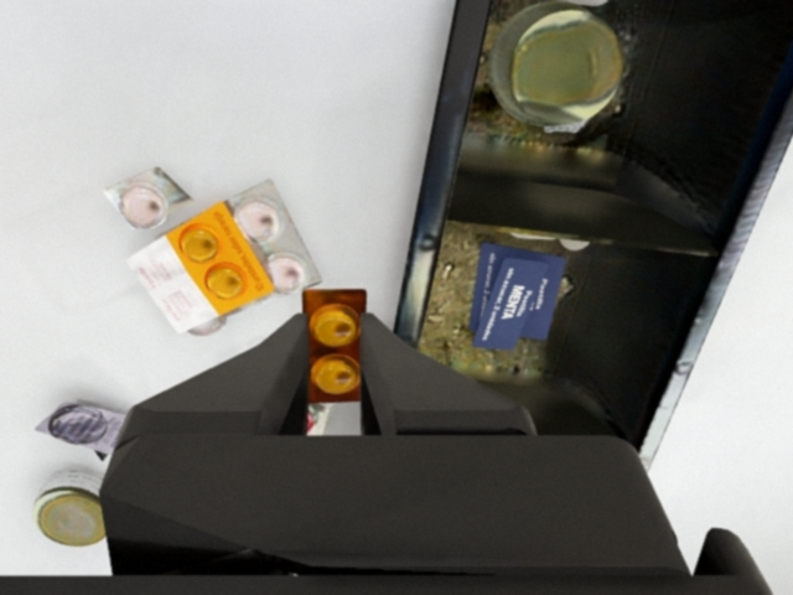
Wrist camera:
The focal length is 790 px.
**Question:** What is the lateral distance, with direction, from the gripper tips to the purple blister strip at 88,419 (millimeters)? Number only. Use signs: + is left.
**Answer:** 80

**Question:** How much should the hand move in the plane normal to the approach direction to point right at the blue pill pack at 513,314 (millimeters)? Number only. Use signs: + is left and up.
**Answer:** -53, -23

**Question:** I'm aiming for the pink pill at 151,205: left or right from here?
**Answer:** left

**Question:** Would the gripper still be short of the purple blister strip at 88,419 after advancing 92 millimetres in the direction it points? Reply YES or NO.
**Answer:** NO

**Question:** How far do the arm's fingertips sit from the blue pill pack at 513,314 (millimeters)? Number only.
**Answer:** 74

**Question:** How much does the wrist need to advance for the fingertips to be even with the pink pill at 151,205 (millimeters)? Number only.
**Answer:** 49

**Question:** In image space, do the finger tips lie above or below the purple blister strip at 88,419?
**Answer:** above

